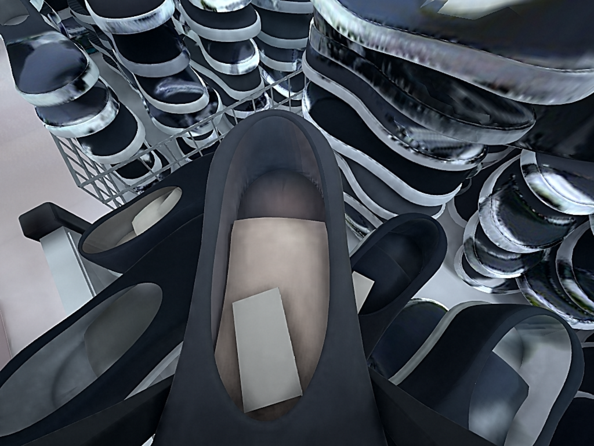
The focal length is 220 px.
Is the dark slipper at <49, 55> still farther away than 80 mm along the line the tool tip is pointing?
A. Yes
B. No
A
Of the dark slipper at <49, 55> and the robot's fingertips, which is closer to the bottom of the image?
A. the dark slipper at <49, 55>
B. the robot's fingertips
B
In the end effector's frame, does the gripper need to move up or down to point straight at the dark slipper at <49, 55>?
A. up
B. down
A
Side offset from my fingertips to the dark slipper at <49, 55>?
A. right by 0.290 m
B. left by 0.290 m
B
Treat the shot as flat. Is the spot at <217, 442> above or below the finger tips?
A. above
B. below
B
